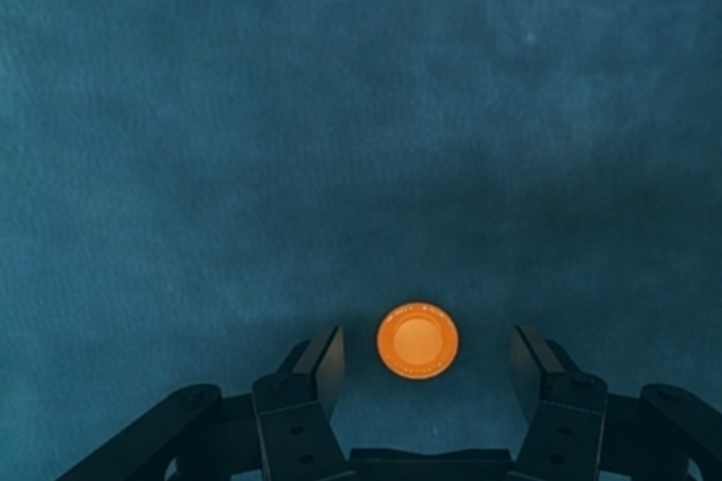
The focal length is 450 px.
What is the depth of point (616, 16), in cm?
14.9
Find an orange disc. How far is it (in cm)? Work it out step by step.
Location: (410, 355)
Edges: (377, 341), (457, 341)
Span in pixels = 457 - 377 = 80 px
Actual span ≈ 2.9 cm
Depth = focal length × actual span / span in pixels = 450 × 2.9 / 80 = 16.3 cm
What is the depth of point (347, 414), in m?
0.183
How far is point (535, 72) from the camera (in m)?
0.153
